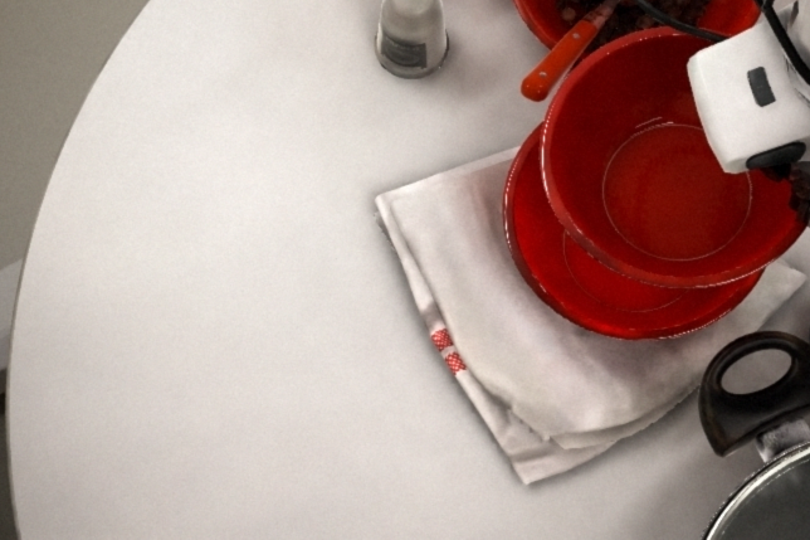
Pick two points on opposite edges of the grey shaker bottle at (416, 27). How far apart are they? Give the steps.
Physical size: about 4.0 cm
Edges: (378, 27), (444, 27)
Apparent size = 444 - 378 = 66 px
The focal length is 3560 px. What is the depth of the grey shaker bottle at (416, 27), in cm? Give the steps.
Depth = focal length * physical size / apparent size = 3560 * 4.0 / 66 = 215.8 cm
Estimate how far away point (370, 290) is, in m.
2.14
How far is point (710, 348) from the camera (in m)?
2.12
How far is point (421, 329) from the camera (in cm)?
213.1
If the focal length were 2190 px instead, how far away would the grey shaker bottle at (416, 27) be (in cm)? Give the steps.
Depth = focal length * physical size / apparent size = 2190 * 4.0 / 66 = 132.7 cm
